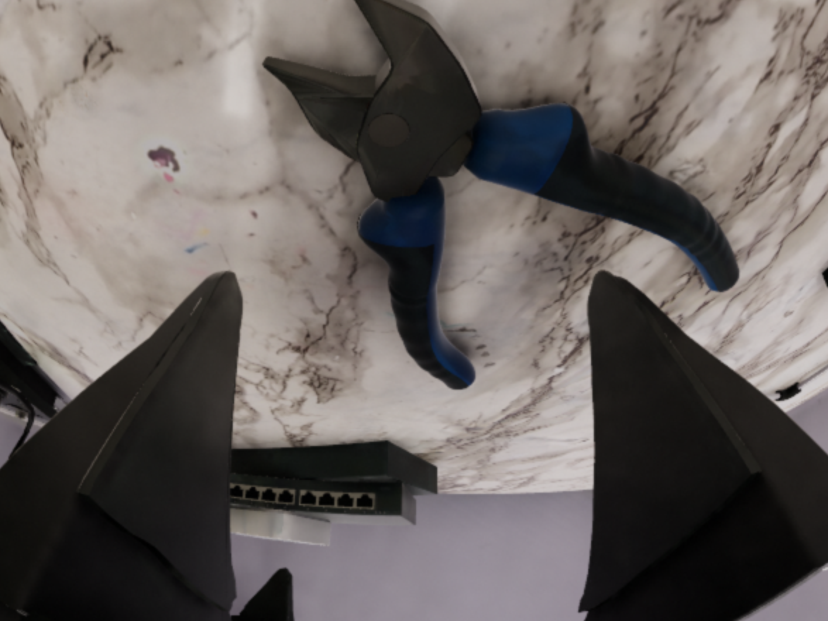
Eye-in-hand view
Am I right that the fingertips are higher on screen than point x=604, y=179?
no
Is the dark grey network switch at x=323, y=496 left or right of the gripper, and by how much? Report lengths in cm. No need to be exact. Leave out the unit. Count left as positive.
+6
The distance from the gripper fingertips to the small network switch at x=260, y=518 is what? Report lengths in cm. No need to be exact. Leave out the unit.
27
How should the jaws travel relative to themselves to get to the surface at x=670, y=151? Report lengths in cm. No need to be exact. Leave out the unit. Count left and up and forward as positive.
(-7, +4, +1)
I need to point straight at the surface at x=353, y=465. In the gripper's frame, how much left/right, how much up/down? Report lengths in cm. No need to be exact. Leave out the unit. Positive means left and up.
(+3, -20)
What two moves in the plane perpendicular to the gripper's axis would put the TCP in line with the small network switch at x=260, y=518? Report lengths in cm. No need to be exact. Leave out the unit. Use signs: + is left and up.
(+11, -23)
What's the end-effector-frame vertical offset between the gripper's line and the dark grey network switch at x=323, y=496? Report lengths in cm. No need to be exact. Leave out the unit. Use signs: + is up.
-22
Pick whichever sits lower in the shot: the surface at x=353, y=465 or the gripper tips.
the surface at x=353, y=465
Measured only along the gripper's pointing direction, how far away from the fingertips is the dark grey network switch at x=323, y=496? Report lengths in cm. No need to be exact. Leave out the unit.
8
